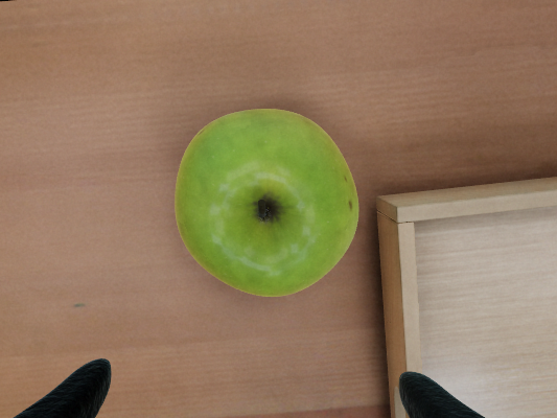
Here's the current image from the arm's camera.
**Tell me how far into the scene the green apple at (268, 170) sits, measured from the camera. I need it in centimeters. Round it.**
Roughly 16 centimeters.

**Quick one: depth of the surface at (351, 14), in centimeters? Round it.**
Roughly 23 centimeters.

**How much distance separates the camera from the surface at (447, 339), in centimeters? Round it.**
Roughly 25 centimeters.

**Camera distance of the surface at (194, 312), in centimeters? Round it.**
Roughly 25 centimeters.

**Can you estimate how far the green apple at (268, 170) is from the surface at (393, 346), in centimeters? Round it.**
Roughly 13 centimeters.

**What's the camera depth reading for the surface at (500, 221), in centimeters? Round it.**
Roughly 24 centimeters.

